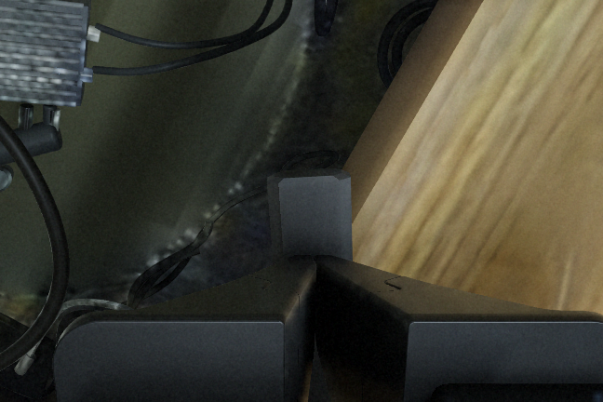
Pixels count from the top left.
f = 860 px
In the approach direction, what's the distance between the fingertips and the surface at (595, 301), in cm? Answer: 4.0 cm forward.
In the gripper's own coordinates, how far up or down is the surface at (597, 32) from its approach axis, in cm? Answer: It's 4.3 cm up in the gripper's frame.
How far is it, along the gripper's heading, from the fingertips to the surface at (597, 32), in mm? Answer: The surface at (597, 32) is 38 mm ahead.
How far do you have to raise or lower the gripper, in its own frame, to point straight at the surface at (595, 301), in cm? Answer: It's 2.9 cm down in the gripper's frame.
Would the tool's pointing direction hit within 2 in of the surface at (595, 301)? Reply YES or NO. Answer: NO
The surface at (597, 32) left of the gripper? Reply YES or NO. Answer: NO
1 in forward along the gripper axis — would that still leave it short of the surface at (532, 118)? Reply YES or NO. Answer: YES
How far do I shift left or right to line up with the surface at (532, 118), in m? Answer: Around 0.054 m to the right.
